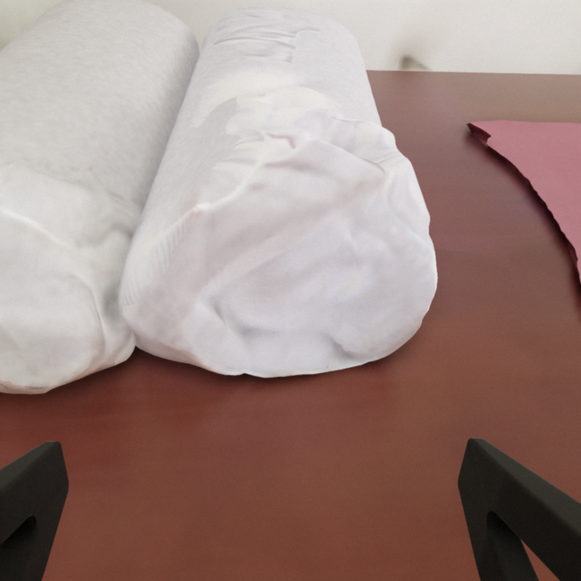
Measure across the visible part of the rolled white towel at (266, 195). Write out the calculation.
Physical span ≈ 12.9 cm
Edge pixels: (162, 157), (435, 256)
Span in pixels = √((435 - 162)² + (256 - 157)²) = 290 px
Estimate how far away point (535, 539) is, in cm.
8.2
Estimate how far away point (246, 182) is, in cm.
16.5
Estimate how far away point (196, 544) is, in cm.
17.8
